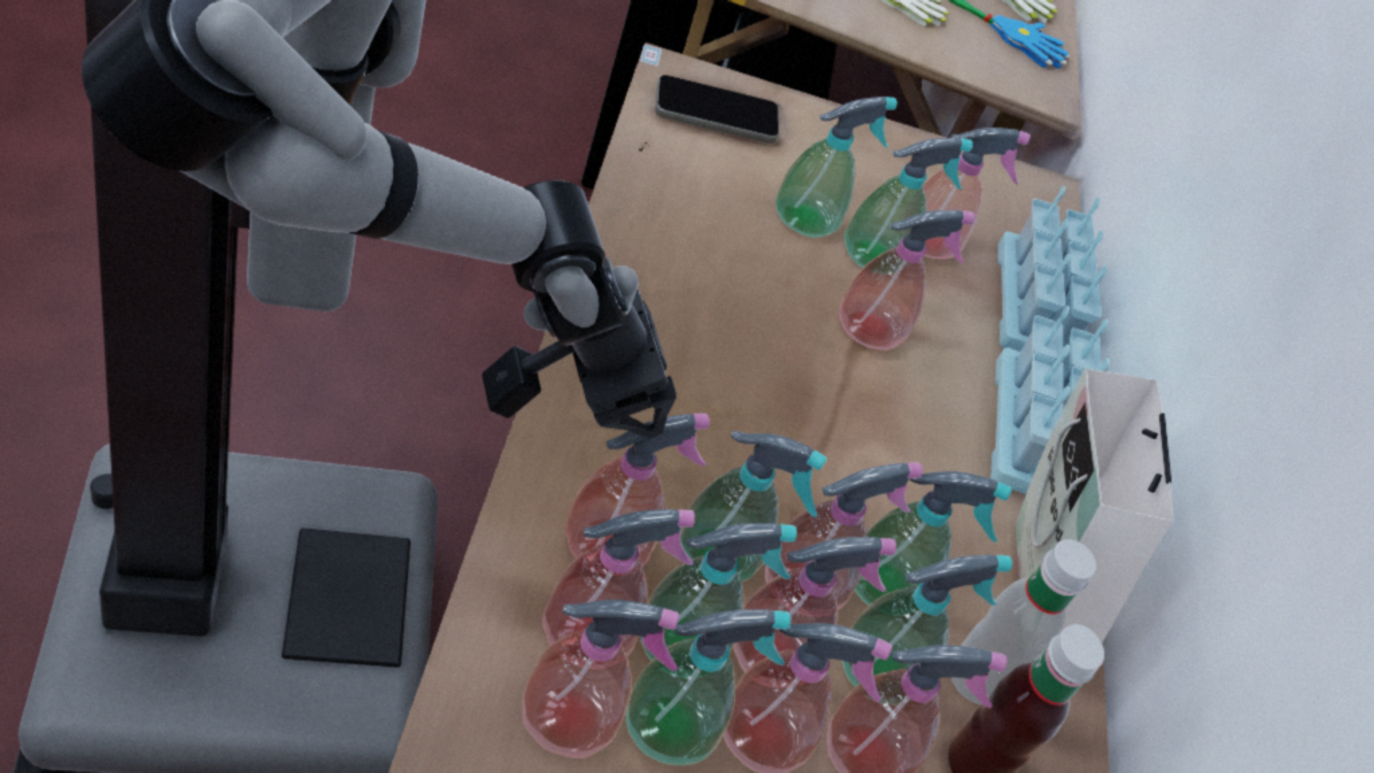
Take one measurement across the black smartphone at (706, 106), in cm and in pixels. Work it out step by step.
True span: about 16.5 cm
Opposite edges: (656, 94), (777, 123)
Span in pixels = sqrt((777 - 656)^2 + (123 - 94)^2) = 124 px
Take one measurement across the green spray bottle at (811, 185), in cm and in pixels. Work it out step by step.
True span: about 8.5 cm
Opposite edges: (786, 174), (850, 202)
Span in pixels = sqrt((850 - 786)^2 + (202 - 174)^2) = 70 px
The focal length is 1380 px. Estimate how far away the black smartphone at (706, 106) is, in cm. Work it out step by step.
Depth = focal length * true span / span in pixels = 1380 * 16.5 / 124 = 183.6 cm
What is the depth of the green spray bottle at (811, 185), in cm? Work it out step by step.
Depth = focal length * true span / span in pixels = 1380 * 8.5 / 70 = 167.6 cm
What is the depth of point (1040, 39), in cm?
211.1
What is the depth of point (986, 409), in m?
1.585
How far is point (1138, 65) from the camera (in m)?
1.878
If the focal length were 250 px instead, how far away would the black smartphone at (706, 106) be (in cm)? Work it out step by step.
Depth = focal length * true span / span in pixels = 250 * 16.5 / 124 = 33.3 cm
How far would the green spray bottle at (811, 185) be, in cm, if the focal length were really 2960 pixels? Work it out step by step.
Depth = focal length * true span / span in pixels = 2960 * 8.5 / 70 = 359.4 cm
